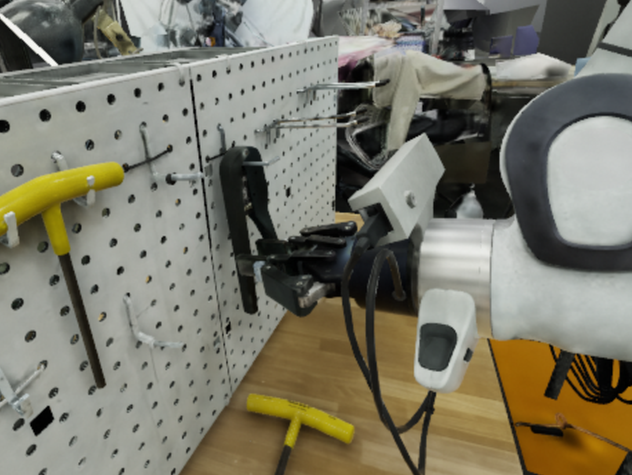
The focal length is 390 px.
**Question:** the depth at the desk lamp @ (43, 21)? A rough figure will do.
**Answer:** 0.59 m.

**Question:** Distance of the black pliers @ (236, 177) from the lens? A rough figure will do.
**Answer:** 0.38 m.

**Question:** Tell me the distance between the desk lamp @ (43, 21) and the black pliers @ (236, 177). A rough figure will do.
**Answer:** 0.54 m.

**Question:** Which object, the double wire hook @ (265, 129) or point (381, 337), has more distance to the camera?
**Answer:** Point (381, 337).

**Question:** Determine whether point (15, 340) is positioned farther from the camera than point (186, 384). Answer yes or no.
**Answer:** No.

**Question:** What depth would a depth sensor at the camera report for point (64, 203)? A rough figure will do.
**Answer:** 0.23 m.

**Question:** Give the depth of point (127, 174) relative to the camera. A rough figure will do.
**Answer:** 0.28 m.

**Question:** In this picture, how far from the camera is point (620, 268)? A rough figure will do.
**Answer:** 0.25 m.

